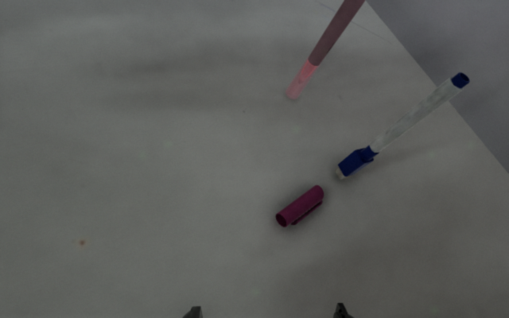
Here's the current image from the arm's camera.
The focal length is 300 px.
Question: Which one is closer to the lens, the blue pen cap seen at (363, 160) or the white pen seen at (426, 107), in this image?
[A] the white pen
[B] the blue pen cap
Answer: A

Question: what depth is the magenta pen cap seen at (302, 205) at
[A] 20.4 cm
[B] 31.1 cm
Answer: A

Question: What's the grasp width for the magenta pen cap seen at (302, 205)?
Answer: 1.4 cm

